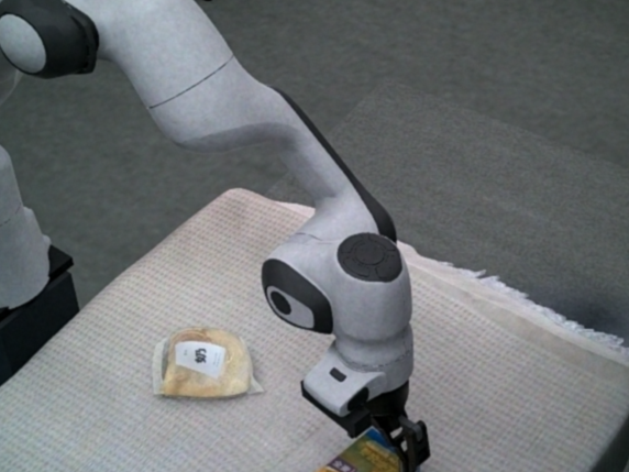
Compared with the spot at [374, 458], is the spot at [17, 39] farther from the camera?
nope
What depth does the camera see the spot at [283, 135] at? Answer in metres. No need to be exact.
1.4 m
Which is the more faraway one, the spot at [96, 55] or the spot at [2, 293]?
the spot at [2, 293]
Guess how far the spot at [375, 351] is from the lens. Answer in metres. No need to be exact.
1.4 m
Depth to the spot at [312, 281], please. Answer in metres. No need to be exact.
1.4 m
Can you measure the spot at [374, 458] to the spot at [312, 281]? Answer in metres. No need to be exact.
0.3 m
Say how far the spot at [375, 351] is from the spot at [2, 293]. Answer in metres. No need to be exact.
0.6 m
